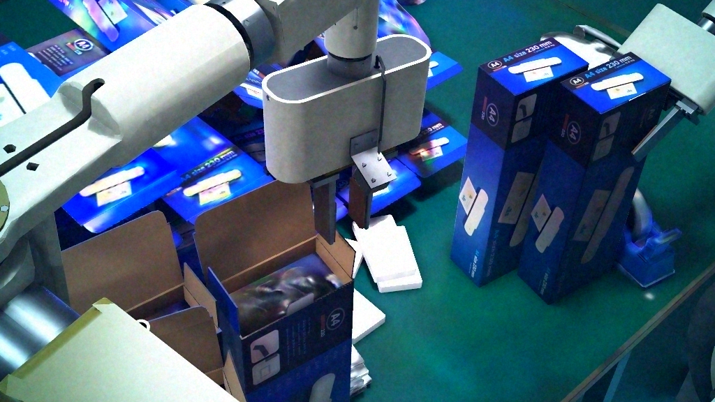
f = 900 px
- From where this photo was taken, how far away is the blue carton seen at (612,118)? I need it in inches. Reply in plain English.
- The z-distance from the camera to the blue carton seen at (612,118) is 43.3 in.
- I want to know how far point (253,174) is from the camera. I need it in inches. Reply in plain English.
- The camera sees point (253,174) at a depth of 43.6 in.
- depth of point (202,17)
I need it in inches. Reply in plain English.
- In camera coordinates, point (202,17) has a depth of 19.6 in.
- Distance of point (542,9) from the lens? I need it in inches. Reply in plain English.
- Looking through the camera, point (542,9) is about 75.8 in away.
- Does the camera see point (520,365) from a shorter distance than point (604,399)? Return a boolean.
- True
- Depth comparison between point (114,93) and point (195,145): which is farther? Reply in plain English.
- Comparing point (195,145) and point (114,93), the more distant object is point (195,145).
